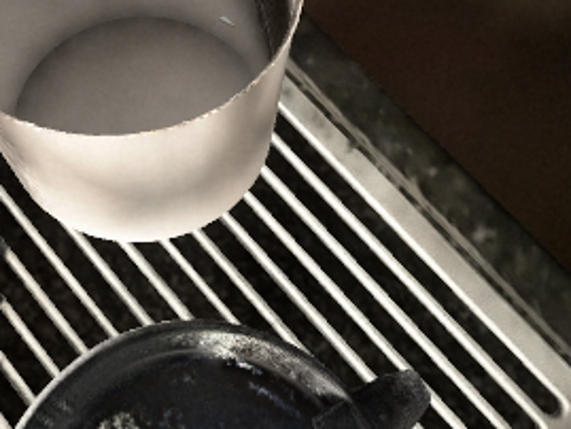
### Range to pixel (268, 264)? (Unit: centimetres)
Around 38.3 cm.

### Range to the white cup at (100, 1)? (Unit: centimetres)
Around 37.9 cm.

### Range to pixel (9, 364)? (Unit: centimetres)
Around 35.9 cm.

### Range to pixel (247, 285)? (Unit: centimetres)
Around 37.9 cm.

### Range to pixel (83, 5)? (Unit: centimetres)
Around 37.5 cm.

### Range to pixel (153, 54)? (Unit: centimetres)
Around 39.2 cm.

### Estimate depth: pixel (247, 124). (Unit: centimetres)
Around 28.1 cm.

